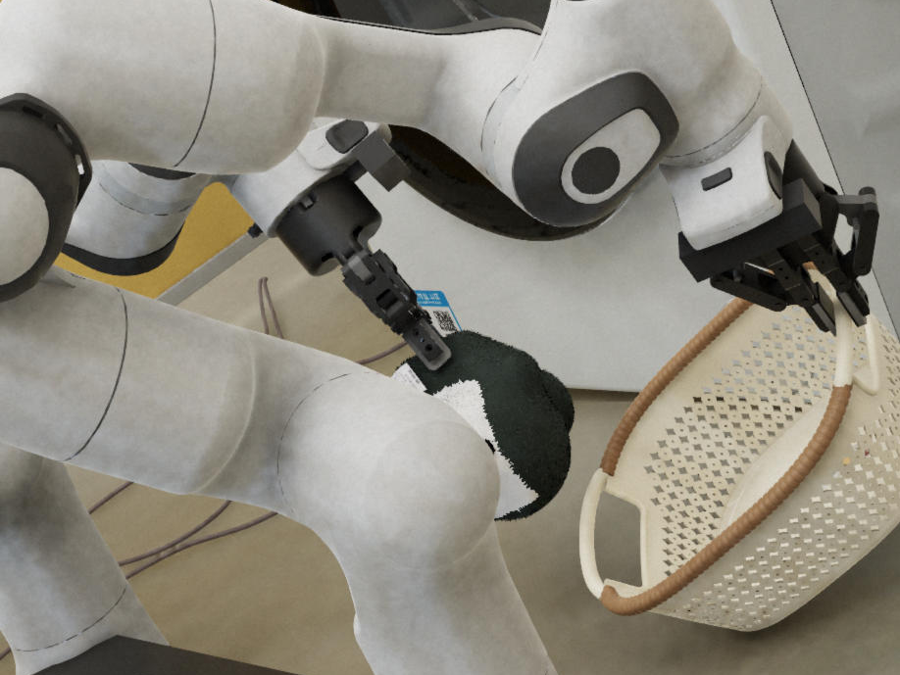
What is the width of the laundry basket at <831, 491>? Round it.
Edge to edge, the laundry basket at <831, 491> spans 1 foot.

